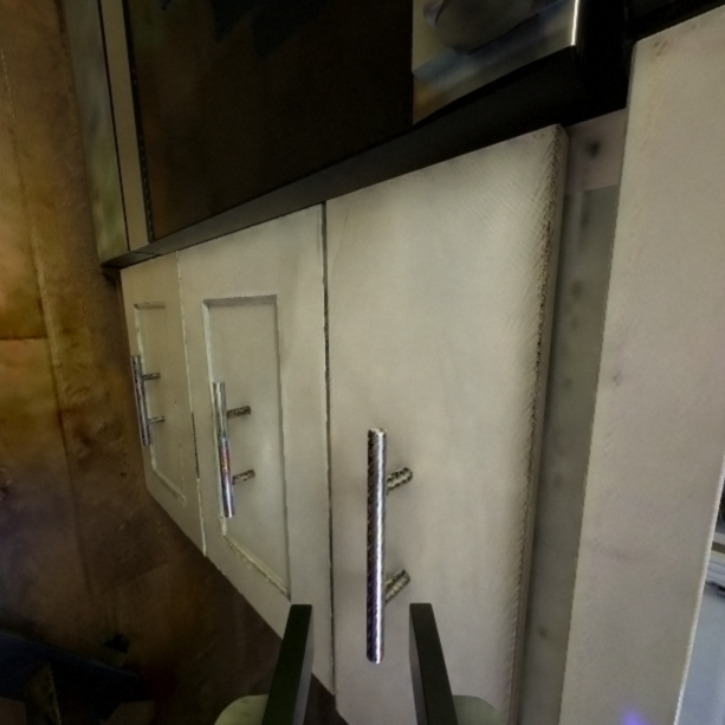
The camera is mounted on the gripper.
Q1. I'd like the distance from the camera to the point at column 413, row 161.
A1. 8.3 inches

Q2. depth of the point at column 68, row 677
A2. 24.6 inches

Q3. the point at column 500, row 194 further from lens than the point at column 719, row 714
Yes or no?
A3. no

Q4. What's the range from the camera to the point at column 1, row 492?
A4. 24.9 inches

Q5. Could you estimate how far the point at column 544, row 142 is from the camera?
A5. 5.8 inches

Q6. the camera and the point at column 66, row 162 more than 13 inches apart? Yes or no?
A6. yes

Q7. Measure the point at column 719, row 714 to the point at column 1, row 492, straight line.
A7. 54.7 inches

